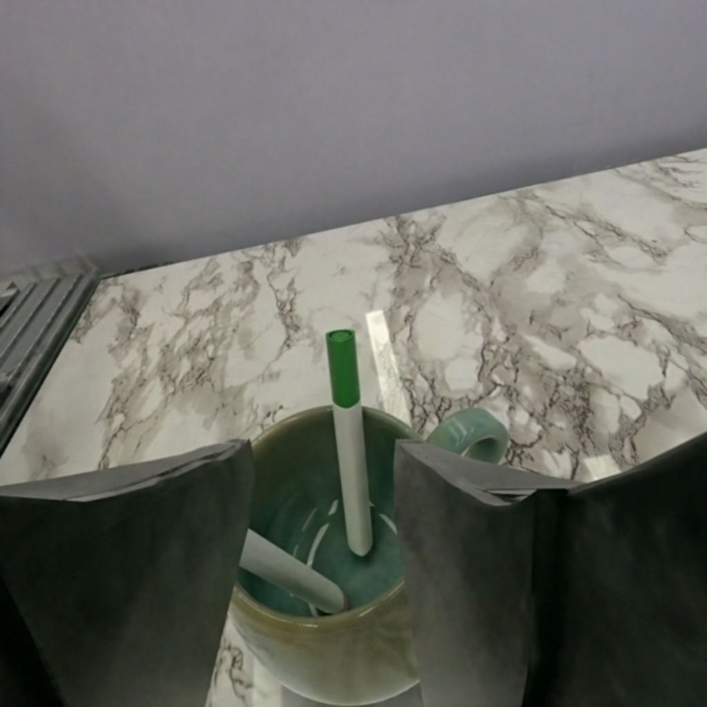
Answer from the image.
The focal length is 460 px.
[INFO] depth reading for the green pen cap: 18 centimetres.
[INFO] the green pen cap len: 3 centimetres.
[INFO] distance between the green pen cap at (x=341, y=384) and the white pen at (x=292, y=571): 8 centimetres.
